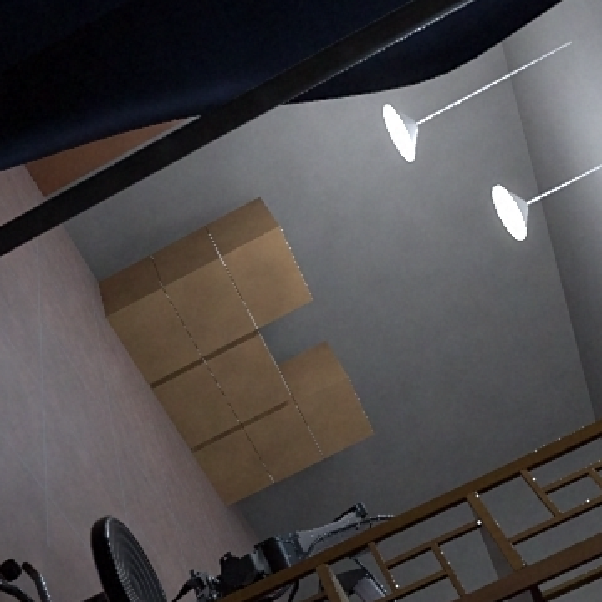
> Let me know the depth of the black round stool near (121, 584). Measure in metres.
About 1.68 meters
> What's the depth to point (236, 89)? Measure in metres.
About 1.06 meters
> Estimate depth: point (519, 10). Measure in metres.
About 1.12 meters
> Estimate the real-world distance between the black round stool near (121, 584) and point (141, 527). Measure in metres.
About 1.83 meters
> Can you measure point (519, 10) to point (236, 89)? Measure in metres.
About 0.34 meters
> Point (141, 527) — depth? Measure in metres.
About 3.46 meters
> Okay, point (42, 343) versus point (0, 229): which one's closer to the camera?
Point (0, 229)
